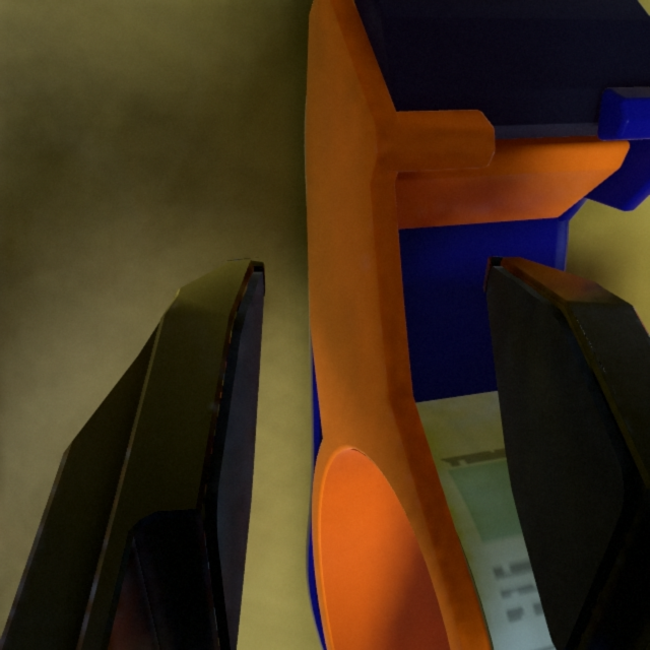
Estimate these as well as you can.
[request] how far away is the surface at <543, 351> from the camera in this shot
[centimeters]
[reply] 8.3 centimeters
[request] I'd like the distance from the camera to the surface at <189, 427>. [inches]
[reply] 2.6 inches
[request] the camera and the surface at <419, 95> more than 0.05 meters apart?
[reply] yes
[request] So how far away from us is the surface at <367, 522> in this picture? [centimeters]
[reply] 16.5 centimeters
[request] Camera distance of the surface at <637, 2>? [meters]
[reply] 0.129 meters
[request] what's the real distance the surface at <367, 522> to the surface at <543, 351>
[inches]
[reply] 3.6 inches
